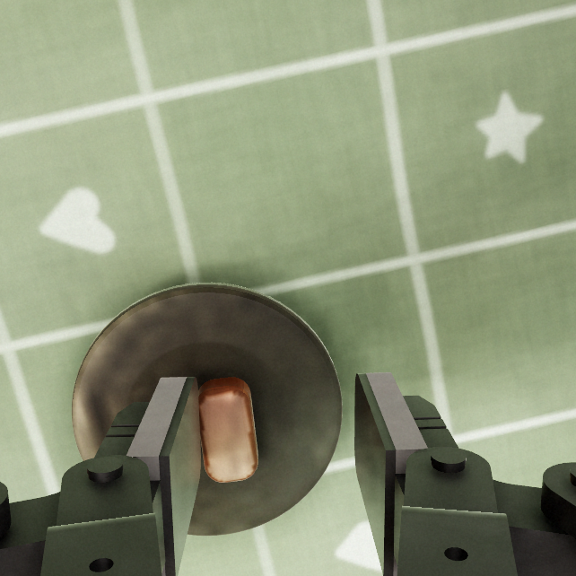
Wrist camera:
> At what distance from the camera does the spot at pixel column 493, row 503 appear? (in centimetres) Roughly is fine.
10 centimetres, roughly.
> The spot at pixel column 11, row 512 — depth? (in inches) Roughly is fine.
About 4 inches.
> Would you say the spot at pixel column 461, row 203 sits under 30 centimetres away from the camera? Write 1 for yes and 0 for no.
1
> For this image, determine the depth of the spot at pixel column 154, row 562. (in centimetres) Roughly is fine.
It's 8 centimetres away.
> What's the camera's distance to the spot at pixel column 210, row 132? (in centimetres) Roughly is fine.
Maybe 17 centimetres.
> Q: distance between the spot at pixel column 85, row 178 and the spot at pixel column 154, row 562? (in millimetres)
108 millimetres or so.
